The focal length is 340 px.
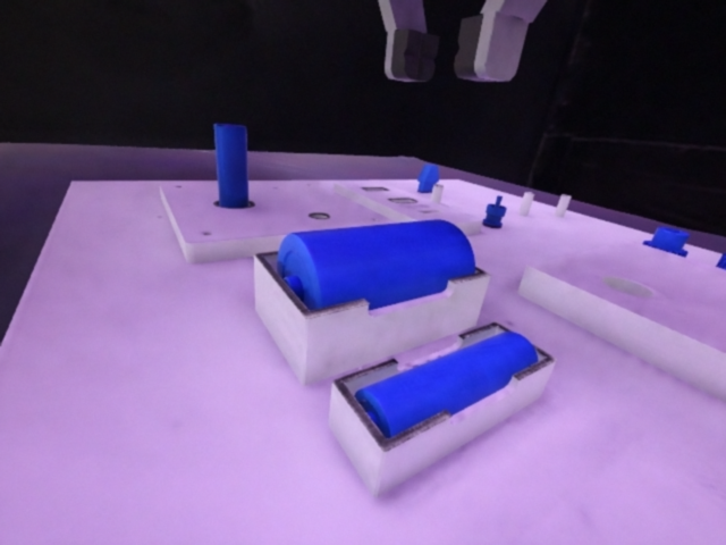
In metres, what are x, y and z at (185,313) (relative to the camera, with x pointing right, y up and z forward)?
(-0.056, -0.013, 0.107)

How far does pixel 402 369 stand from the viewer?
0.080 m

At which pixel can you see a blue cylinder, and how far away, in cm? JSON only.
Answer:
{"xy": [227, 140], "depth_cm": 17.1}

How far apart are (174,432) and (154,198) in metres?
0.191

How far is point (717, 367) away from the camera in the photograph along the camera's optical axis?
0.320ft

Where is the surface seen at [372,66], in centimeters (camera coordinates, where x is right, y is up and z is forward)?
(2.3, 48.5, 79.6)

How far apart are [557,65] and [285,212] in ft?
2.684

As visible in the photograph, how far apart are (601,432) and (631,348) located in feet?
0.157

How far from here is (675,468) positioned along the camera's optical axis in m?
0.075

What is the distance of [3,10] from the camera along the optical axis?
75.6cm

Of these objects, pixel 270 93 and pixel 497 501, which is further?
pixel 270 93

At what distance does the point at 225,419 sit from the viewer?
0.074m

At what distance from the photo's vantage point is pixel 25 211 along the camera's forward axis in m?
0.188

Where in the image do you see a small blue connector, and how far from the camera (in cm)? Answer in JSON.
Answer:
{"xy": [494, 209], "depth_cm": 23.3}

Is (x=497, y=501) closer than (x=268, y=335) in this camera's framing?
Yes

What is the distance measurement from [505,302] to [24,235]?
222 millimetres

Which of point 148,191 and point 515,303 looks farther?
point 148,191

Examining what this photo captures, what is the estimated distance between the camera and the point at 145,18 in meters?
0.773

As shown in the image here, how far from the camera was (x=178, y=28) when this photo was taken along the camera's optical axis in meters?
0.780
